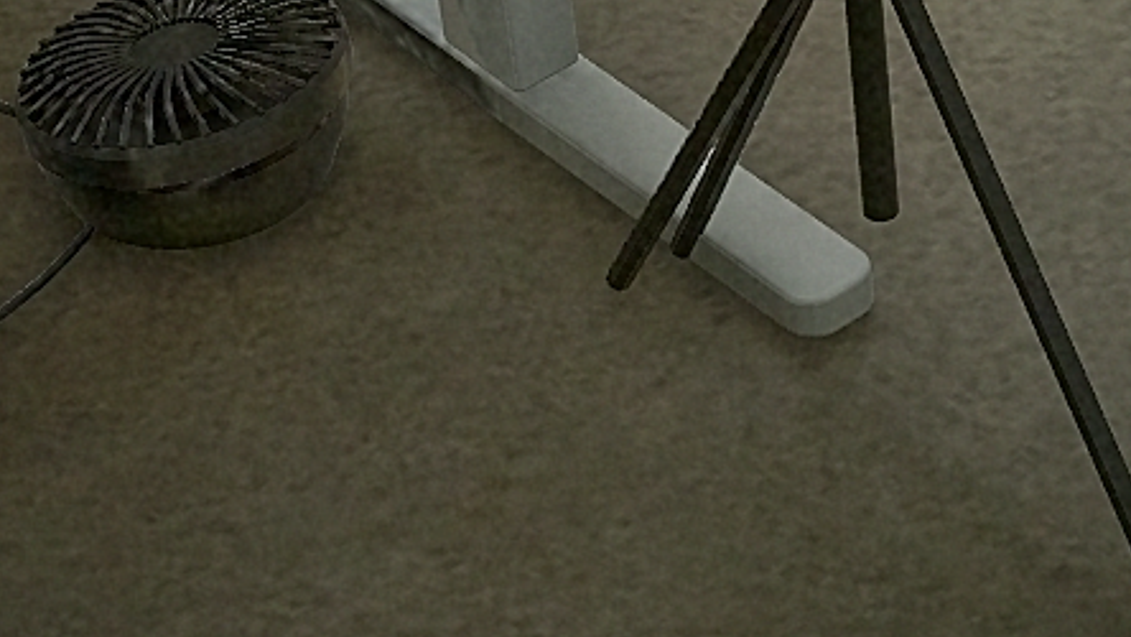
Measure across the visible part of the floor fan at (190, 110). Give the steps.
Physical size ≈ 20.0 cm
Edge pixels: (31, 154), (353, 66)
Size in the image = sqrt((353 - 31)^2 + (154 - 66)^2) = 334 px
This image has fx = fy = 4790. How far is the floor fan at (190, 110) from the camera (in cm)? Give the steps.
Depth = focal length * physical size / size in the image = 4790 * 20.0 / 334 = 286.8 cm
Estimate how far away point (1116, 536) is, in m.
2.579
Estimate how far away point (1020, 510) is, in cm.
260.5
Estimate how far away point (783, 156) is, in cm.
287.3
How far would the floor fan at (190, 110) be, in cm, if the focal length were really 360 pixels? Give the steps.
Depth = focal length * physical size / size in the image = 360 * 20.0 / 334 = 21.6 cm
